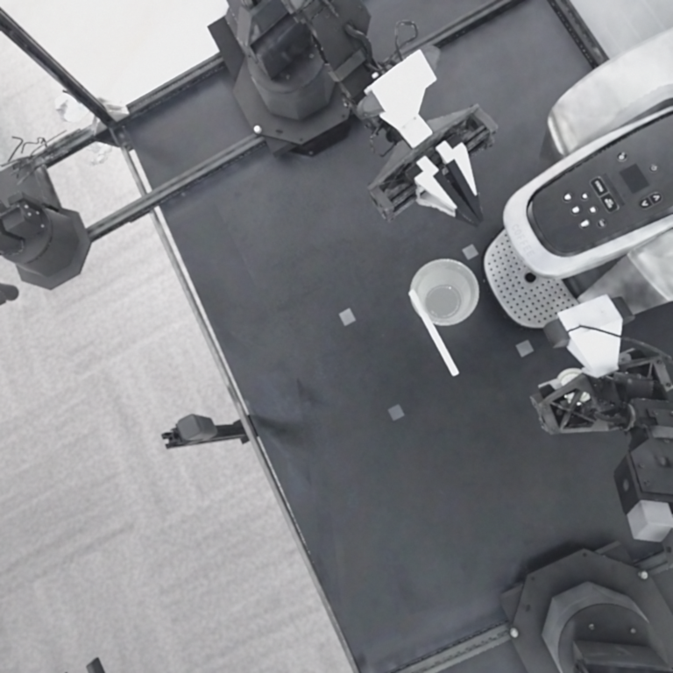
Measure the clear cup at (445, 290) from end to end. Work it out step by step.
Actual size ≈ 9.5 cm
Edge pixels: (420, 316), (467, 269)
Size in pixels = √((467 - 420)² + (316 - 269)²) = 66 px
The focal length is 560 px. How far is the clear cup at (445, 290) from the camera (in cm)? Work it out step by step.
Distance from the camera = focal length × actual size / size in pixels = 560 × 9.5 / 66 = 80.6 cm
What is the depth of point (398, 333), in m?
0.870
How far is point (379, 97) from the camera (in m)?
0.523
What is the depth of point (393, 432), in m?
0.852
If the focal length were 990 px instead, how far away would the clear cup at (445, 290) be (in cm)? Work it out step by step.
Distance from the camera = focal length × actual size / size in pixels = 990 × 9.5 / 66 = 142.5 cm
